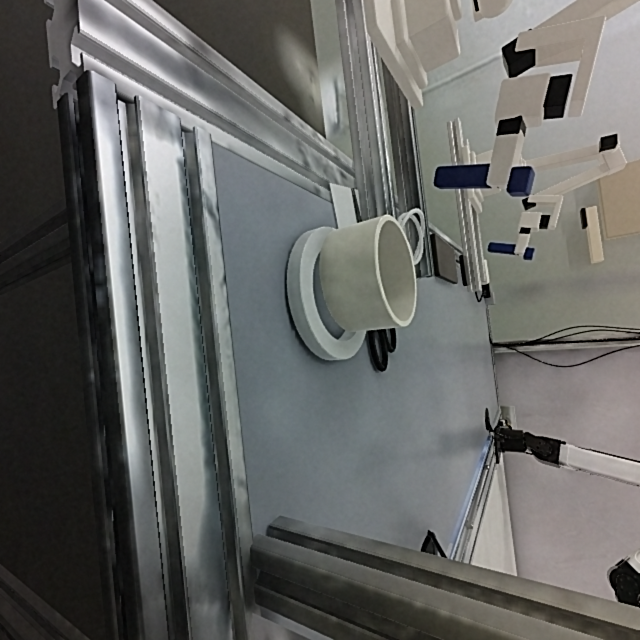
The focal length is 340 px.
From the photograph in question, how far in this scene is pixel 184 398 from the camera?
0.490ft

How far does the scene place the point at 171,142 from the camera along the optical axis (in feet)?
0.518

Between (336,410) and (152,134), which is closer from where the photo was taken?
(152,134)

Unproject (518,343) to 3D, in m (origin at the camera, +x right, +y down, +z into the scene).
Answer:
(0.645, 0.076, 1.094)

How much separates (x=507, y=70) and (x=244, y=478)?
45.9 cm

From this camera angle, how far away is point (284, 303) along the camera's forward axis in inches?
8.87

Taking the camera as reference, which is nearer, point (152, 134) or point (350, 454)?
point (152, 134)

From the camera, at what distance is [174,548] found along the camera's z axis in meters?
0.146

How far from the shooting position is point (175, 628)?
14.4cm

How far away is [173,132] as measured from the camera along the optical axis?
16.0cm

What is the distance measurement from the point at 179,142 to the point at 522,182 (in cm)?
33.7

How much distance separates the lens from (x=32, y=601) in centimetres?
48.2

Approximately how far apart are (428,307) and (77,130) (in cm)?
47.7

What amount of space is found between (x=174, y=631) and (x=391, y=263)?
0.872 ft

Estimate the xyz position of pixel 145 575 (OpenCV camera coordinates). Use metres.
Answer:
(-0.066, 0.097, 0.128)

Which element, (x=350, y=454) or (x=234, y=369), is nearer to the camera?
(x=234, y=369)

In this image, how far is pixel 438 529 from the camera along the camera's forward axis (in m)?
0.450
